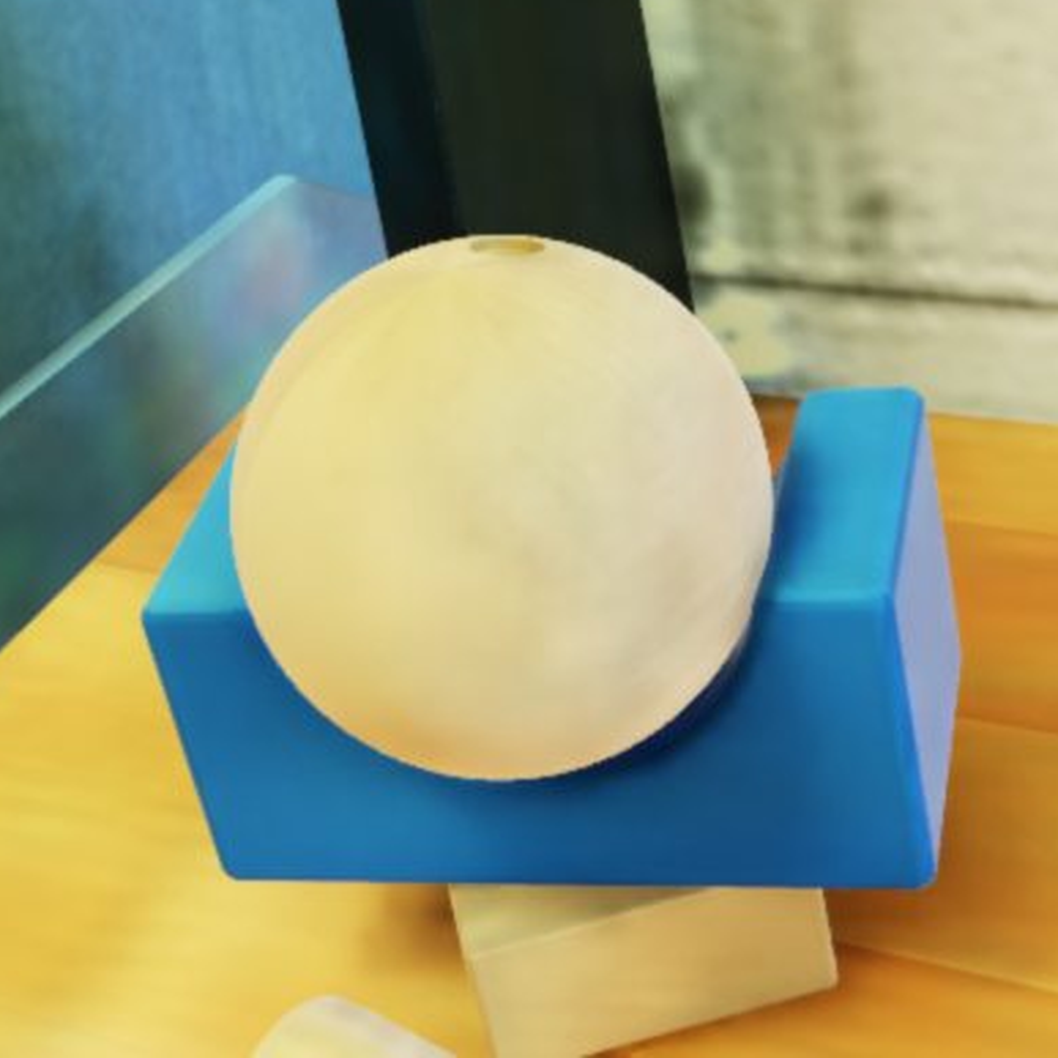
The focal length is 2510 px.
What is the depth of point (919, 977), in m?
0.209
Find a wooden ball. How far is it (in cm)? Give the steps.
Pixel: (512, 455)
Edge pixels: (309, 314), (694, 699)
Size in the image = √((694 - 309)² + (699 - 314)²) = 544 px
Actual size ≈ 4.0 cm
Depth = focal length × actual size / size in the image = 2510 × 4.0 / 544 = 18.5 cm
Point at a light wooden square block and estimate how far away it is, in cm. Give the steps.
Pixel: (608, 985)
Edge pixels: (467, 970), (836, 970)
Size in the image = 836 - 467 = 369 px
Actual size ≈ 3.1 cm
Depth = focal length × actual size / size in the image = 2510 × 3.1 / 369 = 21.1 cm
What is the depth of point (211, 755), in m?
0.204
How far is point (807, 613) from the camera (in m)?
0.184
